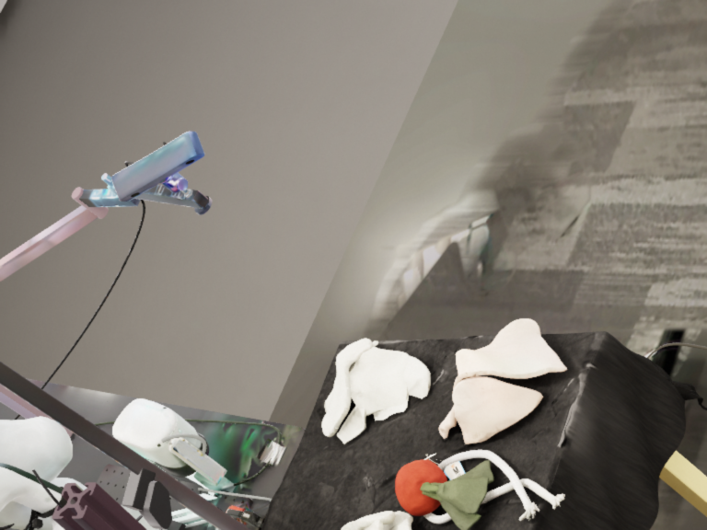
| the peach cloth near (489, 398) depth estimate | 3.6 metres. |
| the white cloth near (380, 372) depth | 3.9 metres. |
| estimated 3D distance, the white rope near (529, 512) to the white cloth near (380, 372) | 0.5 metres. |
| range to the surface at (101, 505) | 2.1 metres. |
| the white rope near (529, 512) camera range | 3.5 metres. |
